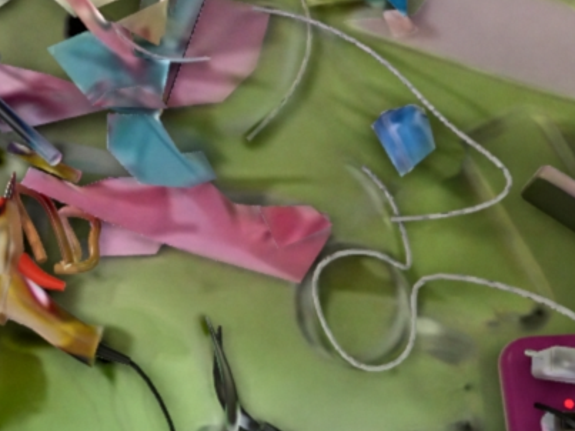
Q1. So how far away from us is the yellow hot glue gun @ [4, 274] in this picture? In millimeters, please.
A1. It's about 713mm away.

Q2. Let me know whether point [224, 194] is farther from the camera than 500mm. Return a boolean.
A2. True

Q3. What's the 3D distance point [334, 340] to the yellow hot glue gun @ [4, 274]? In millimeters, please.
A3. roughly 255mm

Q4. Say how far point [224, 194] is from point [39, 277]. In millimeters, please.
A4. Approximately 161mm.

Q5. How far does point [39, 277] lie from the point of view of this shot? In millimeters, please.
A5. I'd estimate 724mm.

